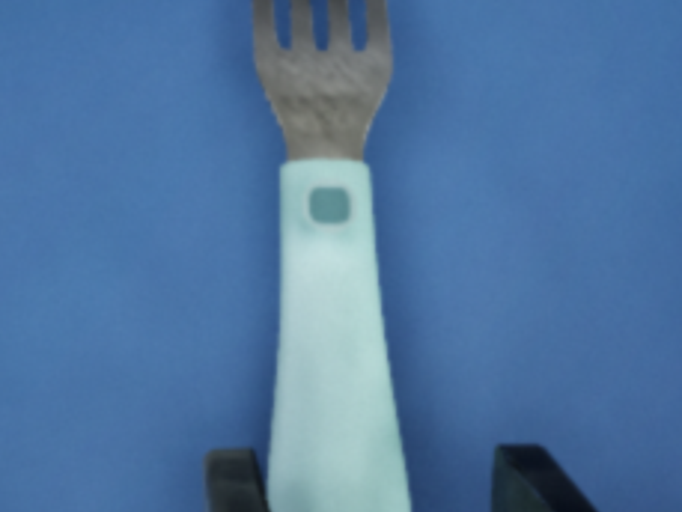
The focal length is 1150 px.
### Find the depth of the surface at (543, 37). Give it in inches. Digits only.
7.9

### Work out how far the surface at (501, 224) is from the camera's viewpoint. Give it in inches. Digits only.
7.6

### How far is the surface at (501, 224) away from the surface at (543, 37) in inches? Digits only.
1.3

